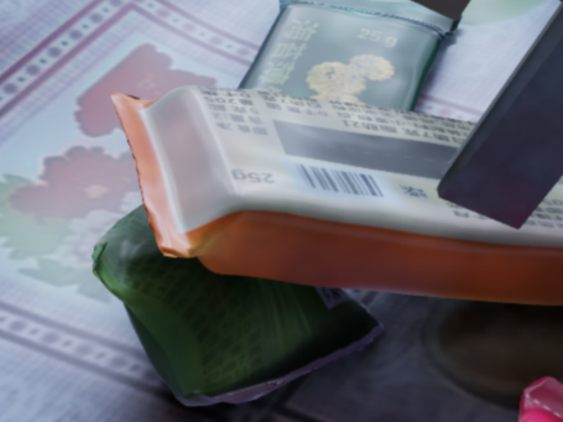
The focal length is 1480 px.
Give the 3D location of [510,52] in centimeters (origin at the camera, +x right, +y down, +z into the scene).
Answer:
(6.7, -4.7, 43.3)

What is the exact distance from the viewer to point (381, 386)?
326 millimetres

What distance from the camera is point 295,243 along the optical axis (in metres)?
0.308

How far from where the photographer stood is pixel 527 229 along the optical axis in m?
0.323

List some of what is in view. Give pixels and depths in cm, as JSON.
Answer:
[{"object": "orange white snack pack", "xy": [232, 189], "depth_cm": 30.5}]

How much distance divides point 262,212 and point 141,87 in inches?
5.27

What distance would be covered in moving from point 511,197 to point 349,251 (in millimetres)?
39

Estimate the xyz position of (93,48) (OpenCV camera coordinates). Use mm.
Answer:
(-54, -47, 435)

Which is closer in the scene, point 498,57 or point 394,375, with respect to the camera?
point 394,375

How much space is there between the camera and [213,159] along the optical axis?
0.315 metres

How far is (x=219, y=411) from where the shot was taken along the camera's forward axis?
323 mm

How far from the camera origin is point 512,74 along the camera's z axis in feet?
0.925

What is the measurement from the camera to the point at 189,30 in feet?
1.466

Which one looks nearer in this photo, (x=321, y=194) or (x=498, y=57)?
(x=321, y=194)

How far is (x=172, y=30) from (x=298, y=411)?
0.162 meters

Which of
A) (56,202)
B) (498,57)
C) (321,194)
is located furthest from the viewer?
(498,57)

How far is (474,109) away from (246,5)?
86 mm

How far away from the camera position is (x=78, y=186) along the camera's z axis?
0.394 meters
